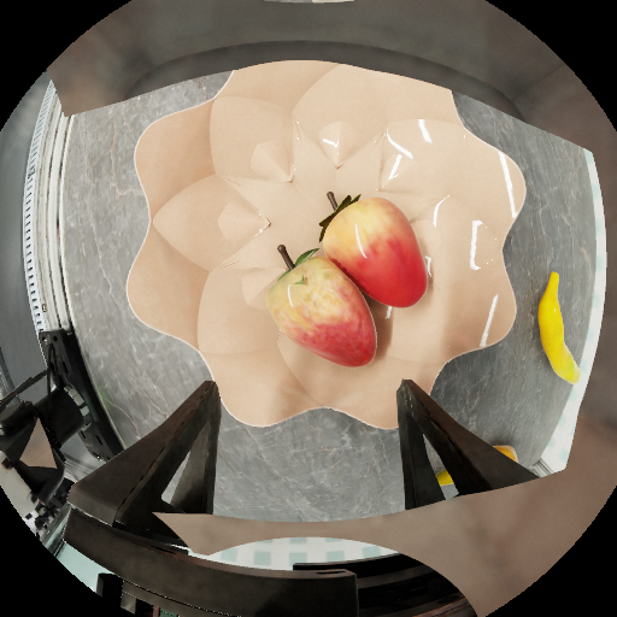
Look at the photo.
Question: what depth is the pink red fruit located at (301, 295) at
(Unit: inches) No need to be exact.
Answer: The pink red fruit located at (301, 295) sits 5 inches from the camera.

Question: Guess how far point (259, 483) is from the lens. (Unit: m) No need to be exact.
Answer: Relative to the camera, point (259, 483) sits at a depth of 0.24 metres.

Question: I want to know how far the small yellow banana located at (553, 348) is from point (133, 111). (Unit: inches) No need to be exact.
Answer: From the small yellow banana located at (553, 348) to point (133, 111) it is 20 inches.

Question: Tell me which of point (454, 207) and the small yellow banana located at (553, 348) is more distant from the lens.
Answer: As for point (454, 207) and the small yellow banana located at (553, 348), the farther away is the small yellow banana located at (553, 348).

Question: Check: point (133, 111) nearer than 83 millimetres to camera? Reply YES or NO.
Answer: NO.

